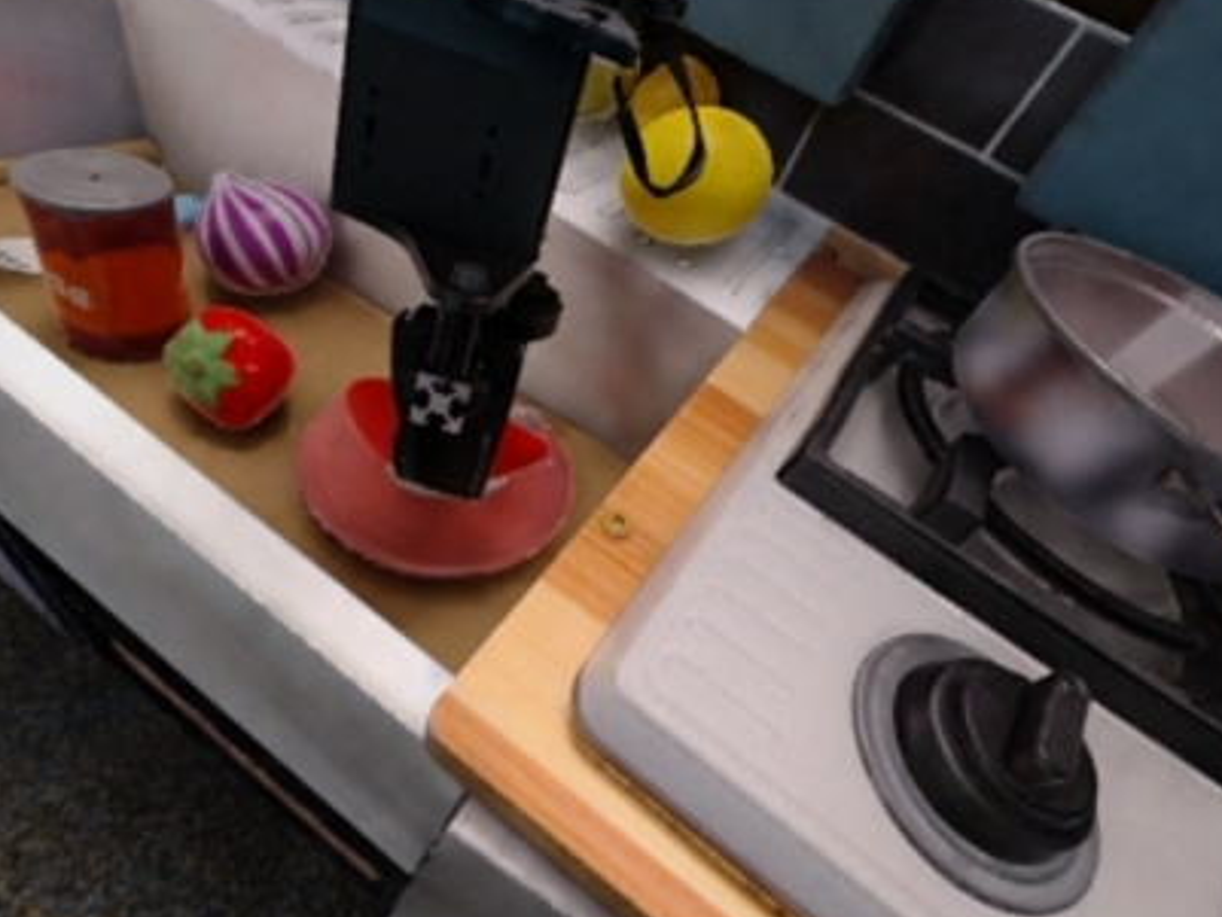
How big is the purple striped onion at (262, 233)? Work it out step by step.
Actual size ≈ 4.9 cm
Edge pixels: (248, 295), (274, 182)
Size in pixels = sqrt((274 - 248)^2 + (295 - 182)^2) = 116 px
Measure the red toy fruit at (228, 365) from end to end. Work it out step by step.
Actual size ≈ 3.5 cm
Edge pixels: (192, 403), (267, 327)
Size in pixels = sqrt((267 - 192)^2 + (403 - 327)^2) = 107 px
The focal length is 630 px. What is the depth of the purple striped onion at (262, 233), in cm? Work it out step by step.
Depth = focal length * actual size / size in pixels = 630 * 4.9 / 116 = 26.6 cm
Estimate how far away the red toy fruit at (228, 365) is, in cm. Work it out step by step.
Depth = focal length * actual size / size in pixels = 630 * 3.5 / 107 = 20.6 cm
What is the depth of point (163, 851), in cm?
49.7
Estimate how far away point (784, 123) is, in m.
0.28
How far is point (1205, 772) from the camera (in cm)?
13.3
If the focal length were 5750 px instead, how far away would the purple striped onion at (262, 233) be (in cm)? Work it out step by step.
Depth = focal length * actual size / size in pixels = 5750 * 4.9 / 116 = 242.9 cm
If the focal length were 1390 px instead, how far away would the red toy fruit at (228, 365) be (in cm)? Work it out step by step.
Depth = focal length * actual size / size in pixels = 1390 * 3.5 / 107 = 45.5 cm
